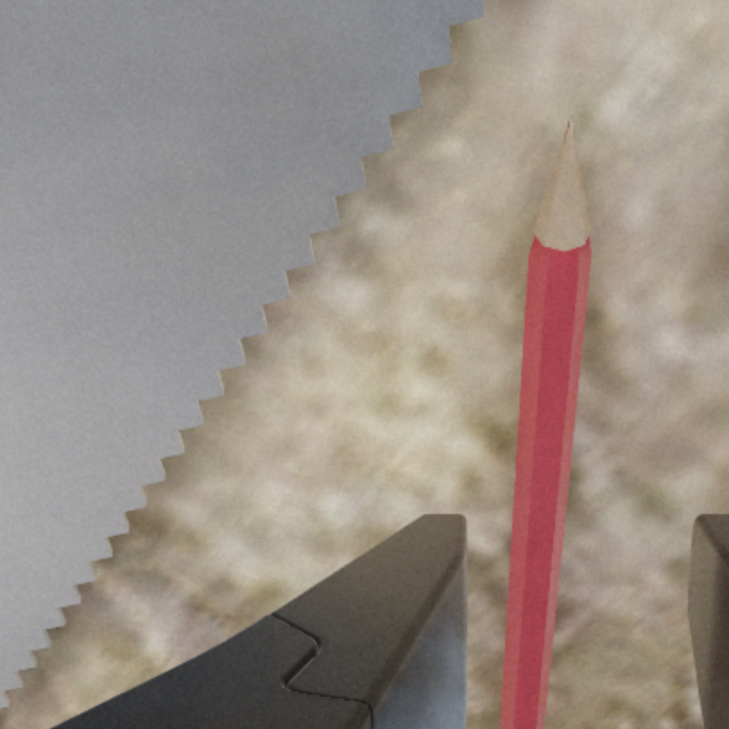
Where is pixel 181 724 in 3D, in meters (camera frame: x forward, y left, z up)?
(0.085, 0.010, -0.019)

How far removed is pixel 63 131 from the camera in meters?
0.129

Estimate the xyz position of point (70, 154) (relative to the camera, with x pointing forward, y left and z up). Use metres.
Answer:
(0.131, 0.023, 0.017)

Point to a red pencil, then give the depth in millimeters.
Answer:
[543,425], 163 millimeters

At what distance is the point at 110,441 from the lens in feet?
0.513

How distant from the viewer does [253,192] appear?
13.4 cm

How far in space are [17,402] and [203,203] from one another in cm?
3.1

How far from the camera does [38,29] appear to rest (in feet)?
0.402

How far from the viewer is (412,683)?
0.102 meters

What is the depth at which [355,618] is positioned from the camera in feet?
0.347

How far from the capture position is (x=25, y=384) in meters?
0.150

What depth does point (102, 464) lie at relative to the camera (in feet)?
0.521
